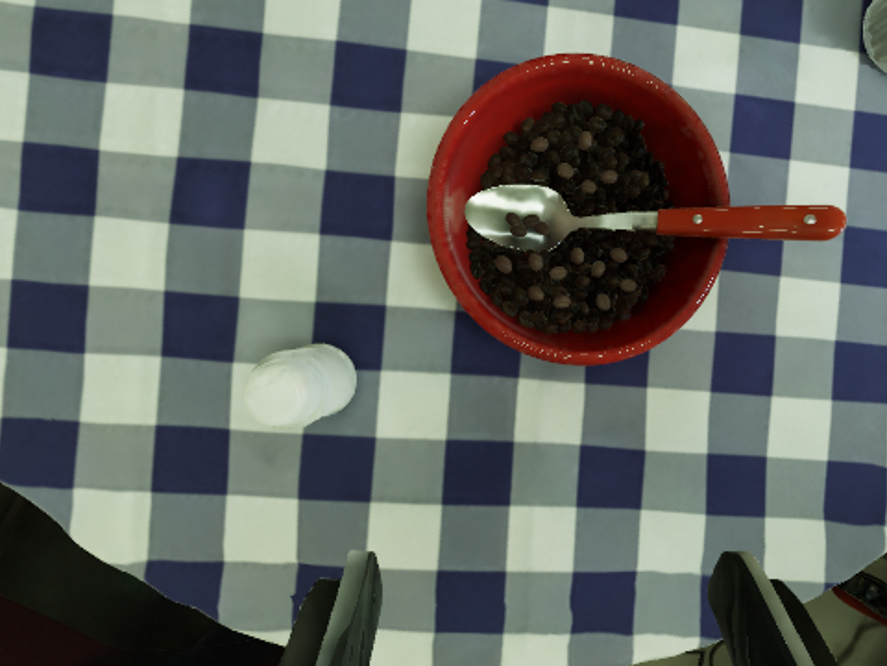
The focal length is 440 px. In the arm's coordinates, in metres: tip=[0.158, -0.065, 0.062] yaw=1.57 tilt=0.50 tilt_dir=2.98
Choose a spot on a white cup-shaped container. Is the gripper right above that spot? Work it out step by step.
White cup-shaped container: at (279, 380)
Where the gripper would land: (494, 418)
Offset right in the image ~ -0.105 m
Offset up in the image ~ 0.033 m
Image right, in the arm's axes = (cos(yaw), sin(yaw)) = (cos(1.57), sin(1.57)) = (0.001, 1.000)
Image up, in the arm's axes = (-sin(yaw), cos(yaw)) = (-1.000, 0.001)
Move = offset right * image right + offset up * image up = -0.105 * (0.001, 1.000) + 0.033 * (-1.000, 0.001) = (-0.033, -0.105) m
Target = tip + move = (0.158, -0.065) + (-0.033, -0.105) = (0.125, -0.170) m
Distance to move = sqrt((-0.033)**2 + (-0.105)**2) = 0.110 m
Lined up (within 0.02 m)? 0.110 >= 0.02, so no
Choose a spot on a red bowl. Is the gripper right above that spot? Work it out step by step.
Red bowl: at (684, 276)
Where the gripper would land: (494, 418)
Offset right in the image ~ 0.105 m
Offset up in the image ~ 0.086 m
Image right, in the arm's axes = (cos(yaw), sin(yaw)) = (cos(1.57), sin(1.57)) = (0.001, 1.000)
Image up, in the arm's axes = (-sin(yaw), cos(yaw)) = (-1.000, 0.001)
Move = offset right * image right + offset up * image up = 0.105 * (0.001, 1.000) + 0.086 * (-1.000, 0.001) = (-0.086, 0.105) m
Target = tip + move = (0.158, -0.065) + (-0.086, 0.105) = (0.072, 0.040) m
Distance to move = sqrt((-0.086)**2 + 0.105**2) = 0.136 m
Lined up (within 0.02 m)? 0.136 >= 0.02, so no
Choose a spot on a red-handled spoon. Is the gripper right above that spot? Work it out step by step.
Red-handled spoon: at (533, 200)
Where the gripper would land: (494, 418)
Offset right in the image ~ 0.023 m
Offset up in the image ~ 0.135 m
Image right, in the arm's axes = (cos(yaw), sin(yaw)) = (cos(1.57), sin(1.57)) = (0.001, 1.000)
Image up, in the arm's axes = (-sin(yaw), cos(yaw)) = (-1.000, 0.001)
Move = offset right * image right + offset up * image up = 0.023 * (0.001, 1.000) + 0.135 * (-1.000, 0.001) = (-0.135, 0.023) m
Target = tip + move = (0.158, -0.065) + (-0.135, 0.023) = (0.023, -0.042) m
Distance to move = sqrt((-0.135)**2 + 0.023**2) = 0.137 m
Lined up (within 0.02 m)? 0.137 >= 0.02, so no
